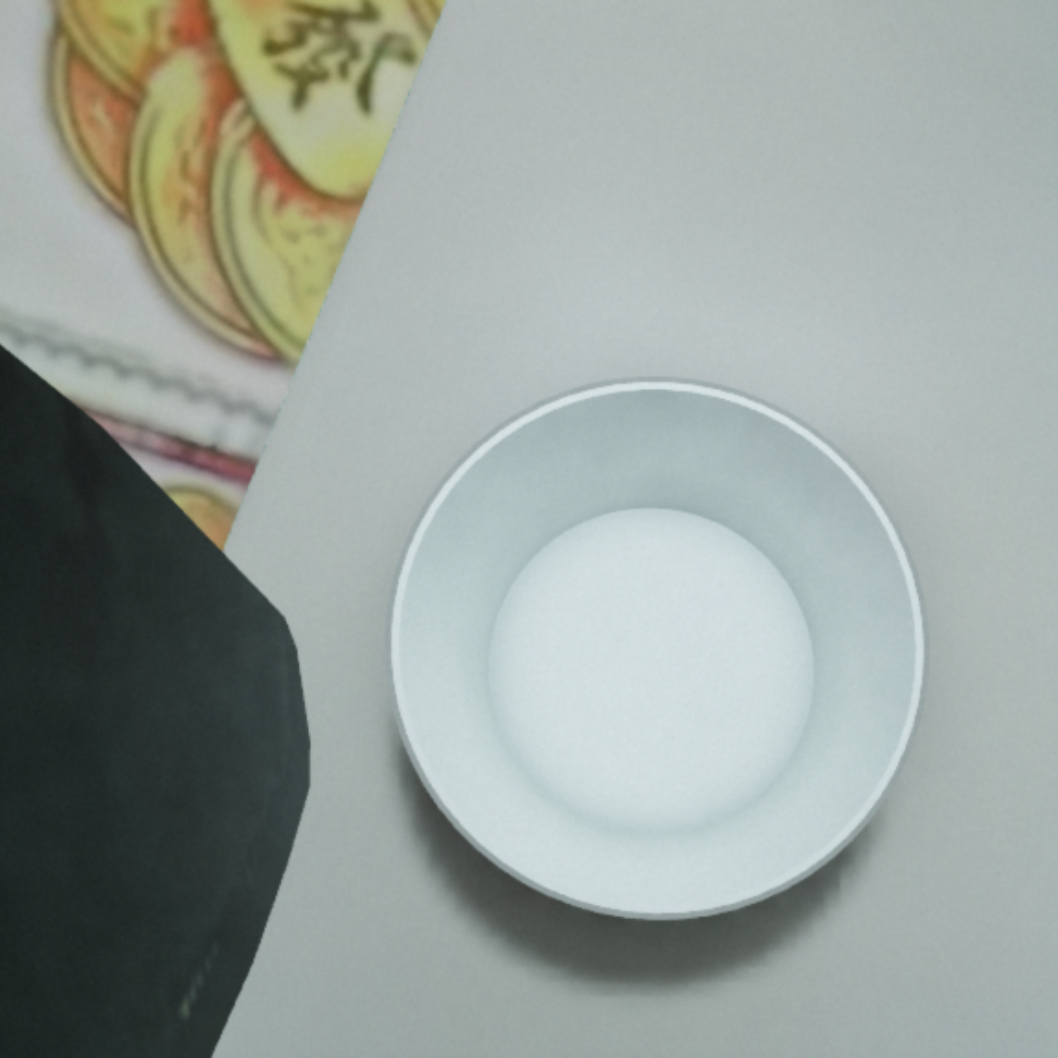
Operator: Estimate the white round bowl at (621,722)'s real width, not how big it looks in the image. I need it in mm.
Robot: Roughly 122 millimetres.
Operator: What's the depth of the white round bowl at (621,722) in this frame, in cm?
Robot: I'd estimate 43 centimetres.
